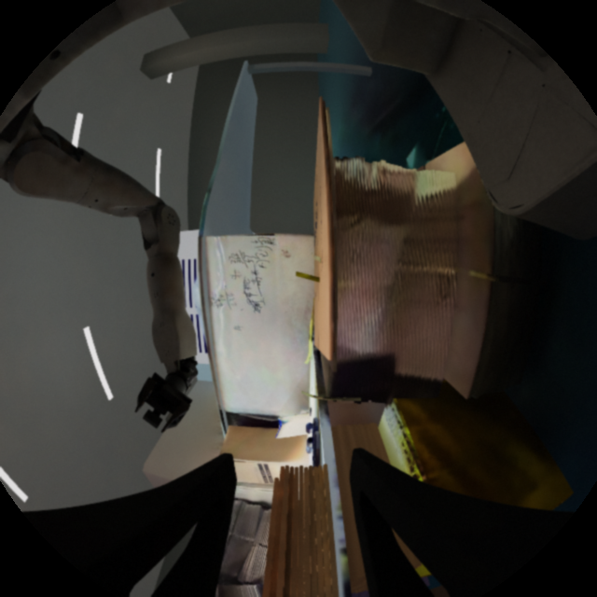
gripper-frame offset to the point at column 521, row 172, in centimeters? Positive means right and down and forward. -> (21.9, -17.4, 8.1)
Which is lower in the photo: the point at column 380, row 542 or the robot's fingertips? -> the point at column 380, row 542
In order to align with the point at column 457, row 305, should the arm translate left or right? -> right
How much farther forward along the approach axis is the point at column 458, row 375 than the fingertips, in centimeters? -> 28.0
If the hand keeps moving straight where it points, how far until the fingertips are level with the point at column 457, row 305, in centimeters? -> 30.3
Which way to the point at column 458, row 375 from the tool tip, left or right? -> right
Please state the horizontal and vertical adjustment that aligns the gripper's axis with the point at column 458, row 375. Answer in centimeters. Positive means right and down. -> (28.9, 9.7)
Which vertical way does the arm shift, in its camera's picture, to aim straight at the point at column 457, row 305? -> up
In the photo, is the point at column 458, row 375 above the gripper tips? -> yes
